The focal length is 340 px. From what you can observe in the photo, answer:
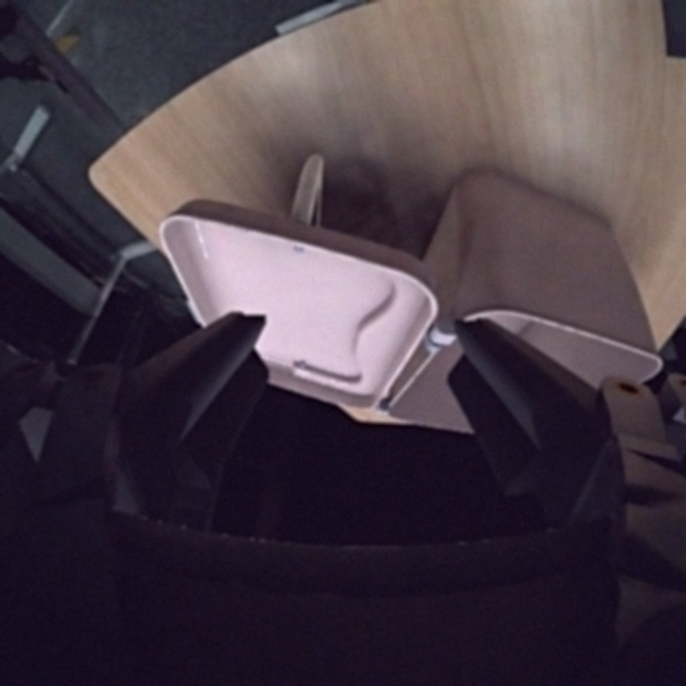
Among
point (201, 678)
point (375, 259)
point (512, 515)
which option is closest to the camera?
point (201, 678)

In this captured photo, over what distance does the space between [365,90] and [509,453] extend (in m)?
0.21

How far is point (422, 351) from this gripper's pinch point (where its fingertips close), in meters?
0.12

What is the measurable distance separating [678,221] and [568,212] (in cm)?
12.2

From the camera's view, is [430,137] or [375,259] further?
[430,137]

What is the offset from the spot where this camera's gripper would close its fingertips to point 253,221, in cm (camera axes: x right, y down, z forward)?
(-4.7, -5.8, 3.9)

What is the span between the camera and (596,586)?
0.02 meters

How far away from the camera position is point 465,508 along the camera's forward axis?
1552 millimetres

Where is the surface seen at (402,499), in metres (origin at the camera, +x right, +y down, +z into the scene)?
(0.312, 0.816, 1.626)

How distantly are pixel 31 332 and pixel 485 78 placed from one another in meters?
2.05

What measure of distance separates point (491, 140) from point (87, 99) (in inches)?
46.60

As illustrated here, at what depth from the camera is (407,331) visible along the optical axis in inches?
8.26

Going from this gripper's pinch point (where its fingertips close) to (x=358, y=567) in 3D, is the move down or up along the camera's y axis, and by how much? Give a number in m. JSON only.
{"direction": "down", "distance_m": 0.018}

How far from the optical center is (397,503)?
1.64 meters

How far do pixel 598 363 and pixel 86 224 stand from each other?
1.86 metres

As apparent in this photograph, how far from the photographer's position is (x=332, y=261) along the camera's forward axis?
185mm

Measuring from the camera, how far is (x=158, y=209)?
0.932 feet

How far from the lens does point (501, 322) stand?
35.6cm

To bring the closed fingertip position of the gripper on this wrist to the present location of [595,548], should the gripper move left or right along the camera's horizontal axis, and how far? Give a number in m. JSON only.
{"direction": "right", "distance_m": 0.019}

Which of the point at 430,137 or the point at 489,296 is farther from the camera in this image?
the point at 430,137

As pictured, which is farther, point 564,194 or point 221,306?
point 221,306

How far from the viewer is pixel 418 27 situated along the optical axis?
0.12 metres

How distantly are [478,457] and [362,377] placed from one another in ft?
5.30

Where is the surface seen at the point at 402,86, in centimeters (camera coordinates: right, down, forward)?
(3.5, -15.2, 15.9)

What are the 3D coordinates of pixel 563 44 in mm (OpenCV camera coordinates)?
(121, -163, 105)

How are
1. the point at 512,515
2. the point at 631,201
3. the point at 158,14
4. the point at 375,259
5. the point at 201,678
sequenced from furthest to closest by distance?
the point at 512,515
the point at 158,14
the point at 631,201
the point at 375,259
the point at 201,678

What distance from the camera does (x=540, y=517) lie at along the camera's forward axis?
137.5 cm
